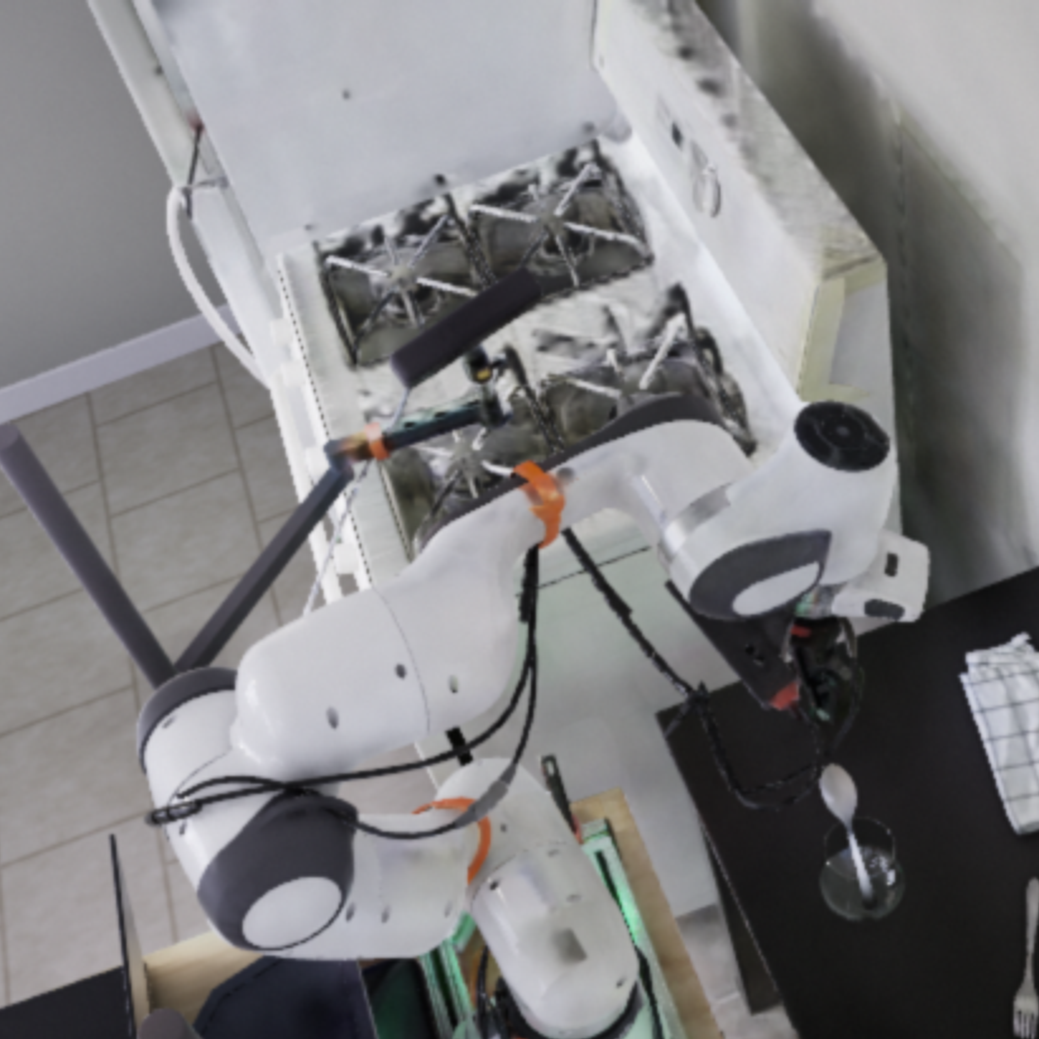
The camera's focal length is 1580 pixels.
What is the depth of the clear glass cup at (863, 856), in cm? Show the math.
True size ≈ 10.8 cm
Edge pixels: (863, 817), (863, 924)
Apparent size = 924 - 817 = 107 px
Distance = focal length × true size / apparent size = 1580 × 10.8 / 107 = 159.5 cm
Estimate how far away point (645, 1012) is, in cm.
152.8
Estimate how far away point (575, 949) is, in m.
1.236
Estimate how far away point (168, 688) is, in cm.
111.7
